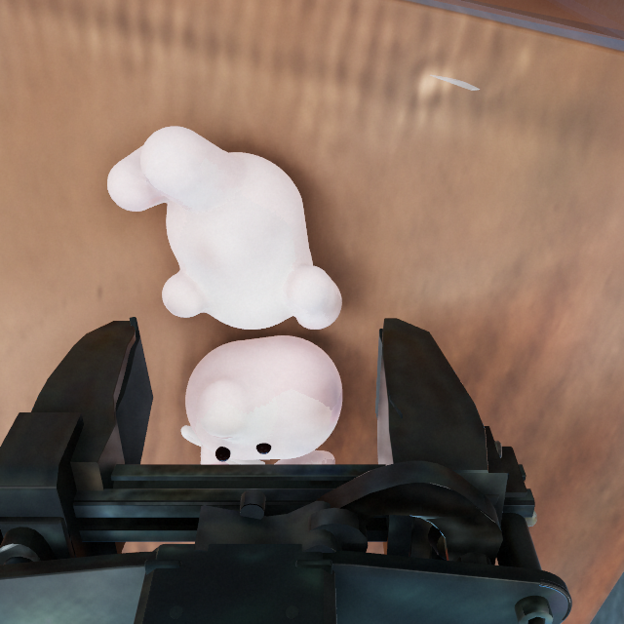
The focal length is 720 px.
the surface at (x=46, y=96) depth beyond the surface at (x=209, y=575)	2.0 in
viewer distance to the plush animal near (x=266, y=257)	5.8 in
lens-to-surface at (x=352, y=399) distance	7.9 in
